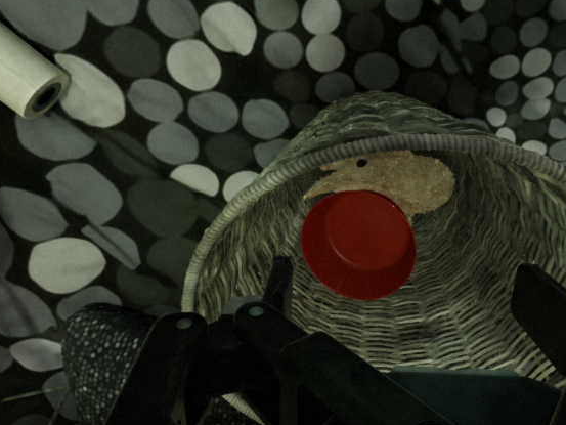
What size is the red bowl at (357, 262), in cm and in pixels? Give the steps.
Actual size ≈ 11.9 cm
Opposite edges: (301, 244), (416, 244)
Apparent size = 416 − 301 = 115 px
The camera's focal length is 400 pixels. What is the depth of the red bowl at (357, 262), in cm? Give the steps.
Depth = focal length × actual size ÷ apparent size = 400 × 11.9 ÷ 115 = 41.4 cm
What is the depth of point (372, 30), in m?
0.399
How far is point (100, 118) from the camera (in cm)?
44.1
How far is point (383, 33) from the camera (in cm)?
40.4
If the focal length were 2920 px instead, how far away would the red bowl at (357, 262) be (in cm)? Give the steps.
Depth = focal length × actual size ÷ apparent size = 2920 × 11.9 ÷ 115 = 302.2 cm
